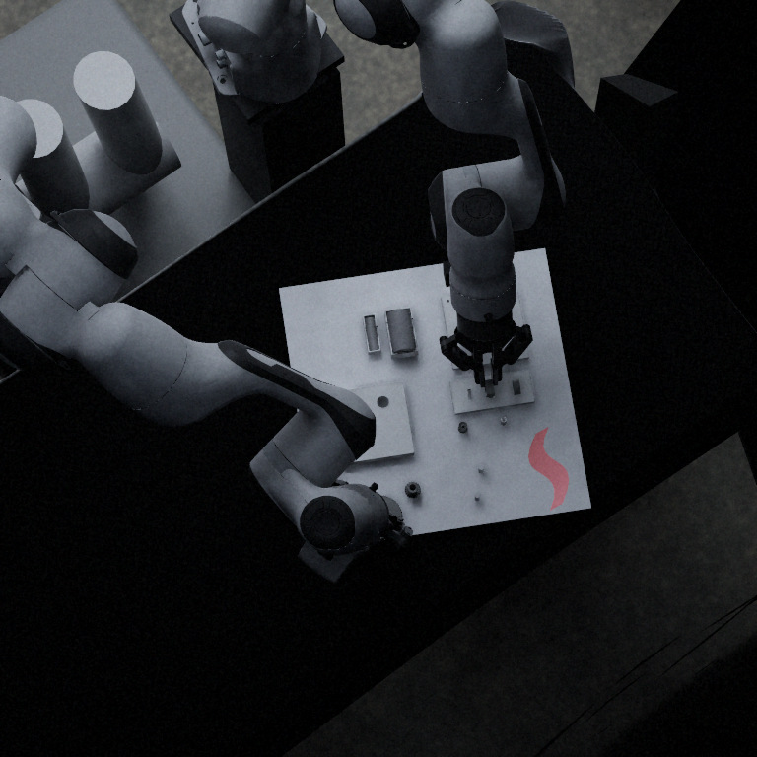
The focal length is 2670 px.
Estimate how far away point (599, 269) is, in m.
3.804
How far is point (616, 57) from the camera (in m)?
4.689
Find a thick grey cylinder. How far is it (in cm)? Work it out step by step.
Pixel: (402, 336)
Edges: (397, 309), (404, 351)
Size in pixels = √((404 − 397)² + (351 − 309)²) = 43 px
Actual size ≈ 6.2 cm
Distance = focal length × actual size ÷ size in pixels = 2670 × 6.2 ÷ 43 = 385.0 cm
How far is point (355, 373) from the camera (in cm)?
376.2
